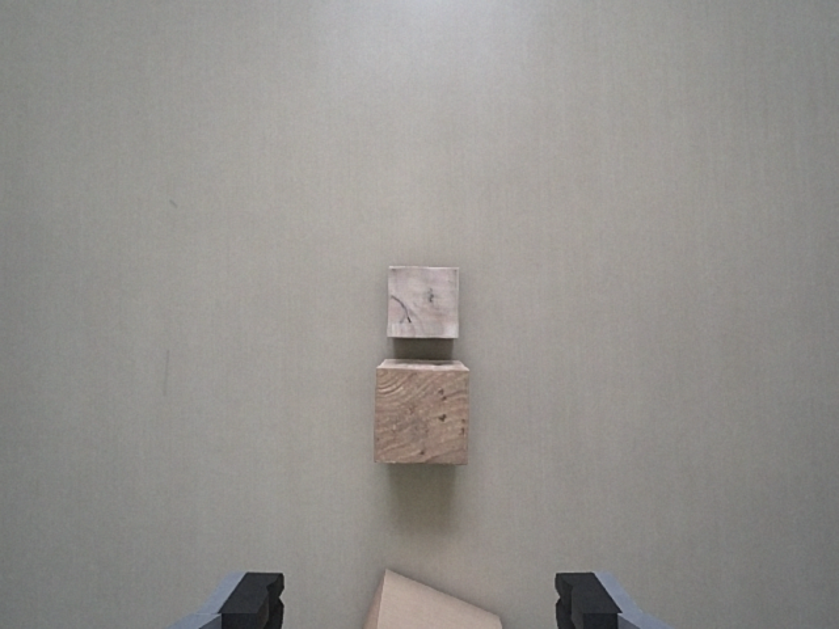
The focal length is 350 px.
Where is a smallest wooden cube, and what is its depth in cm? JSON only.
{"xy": [431, 296], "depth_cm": 19.8}
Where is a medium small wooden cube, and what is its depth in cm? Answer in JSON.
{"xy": [429, 397], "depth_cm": 18.6}
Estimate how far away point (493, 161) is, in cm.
24.1
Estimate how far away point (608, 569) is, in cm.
23.1
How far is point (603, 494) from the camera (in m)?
0.233
